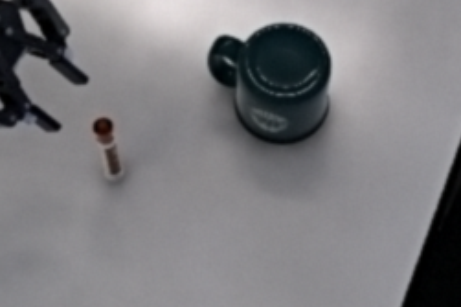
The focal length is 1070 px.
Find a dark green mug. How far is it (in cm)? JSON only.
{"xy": [278, 57], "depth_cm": 110.1}
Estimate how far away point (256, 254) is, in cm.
108.6
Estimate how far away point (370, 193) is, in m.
1.130
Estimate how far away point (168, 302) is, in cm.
105.4
